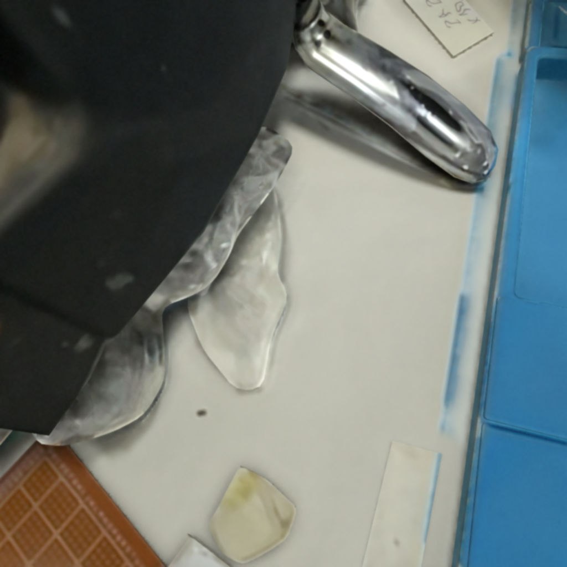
Depth of the cream small packet located at [256, 500] from the viewer? A rough figure will do. Reply in plain English.
In camera coordinates, the cream small packet located at [256, 500] has a depth of 16 centimetres.
Okay, the point at [544, 552] versus the white paper note located at [445, 14]: which one's closer to the camera? Reply in plain English.
Looking at the point at [544, 552] and the white paper note located at [445, 14], what sits nearer the lens is the point at [544, 552].
How much distance lies between the cream rectangular strip located at [404, 547] and the cream small packet located at [256, 500], point to point? A rough figure will do. Reply in plain English.
Between the cream rectangular strip located at [404, 547] and the cream small packet located at [256, 500], the distance is 5 centimetres.
Let me know the depth of the cream rectangular strip located at [404, 547]. A rough figure will do. Reply in plain English.
Seen from the camera, the cream rectangular strip located at [404, 547] lies at a depth of 15 centimetres.
